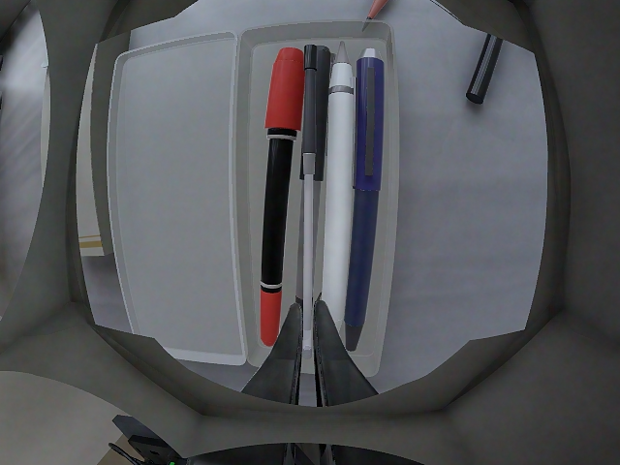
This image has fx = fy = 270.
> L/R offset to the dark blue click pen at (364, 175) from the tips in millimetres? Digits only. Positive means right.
22
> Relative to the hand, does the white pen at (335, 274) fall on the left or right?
right
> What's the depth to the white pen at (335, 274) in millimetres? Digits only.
114
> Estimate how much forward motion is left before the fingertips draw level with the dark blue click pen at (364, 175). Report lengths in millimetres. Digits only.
28
